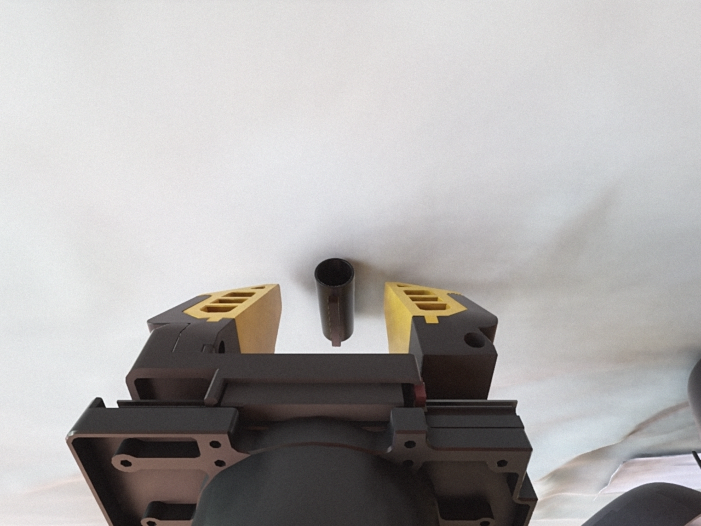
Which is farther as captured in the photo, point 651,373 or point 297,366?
point 651,373

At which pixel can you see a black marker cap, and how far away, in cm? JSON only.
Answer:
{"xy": [334, 280], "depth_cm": 18.3}

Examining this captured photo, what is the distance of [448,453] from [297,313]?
0.13m

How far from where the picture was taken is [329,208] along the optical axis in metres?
0.15

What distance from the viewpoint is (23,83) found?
0.12 meters

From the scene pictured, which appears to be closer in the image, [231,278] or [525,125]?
[525,125]

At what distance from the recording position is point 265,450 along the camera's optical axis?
0.08 meters

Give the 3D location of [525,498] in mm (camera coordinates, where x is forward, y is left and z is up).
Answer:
(91, -40, -54)

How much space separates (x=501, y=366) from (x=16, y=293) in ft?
0.88

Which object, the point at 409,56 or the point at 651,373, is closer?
the point at 409,56

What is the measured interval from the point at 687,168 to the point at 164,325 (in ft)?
0.60

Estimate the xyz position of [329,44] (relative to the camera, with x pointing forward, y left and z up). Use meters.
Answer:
(0.110, 0.006, 0.061)

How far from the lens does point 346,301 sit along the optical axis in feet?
0.56

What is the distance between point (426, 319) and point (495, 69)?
7.6 cm

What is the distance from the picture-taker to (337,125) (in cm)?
12.9

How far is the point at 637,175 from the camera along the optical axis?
144mm

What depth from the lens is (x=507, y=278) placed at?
0.18 meters

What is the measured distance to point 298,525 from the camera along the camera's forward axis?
68 millimetres
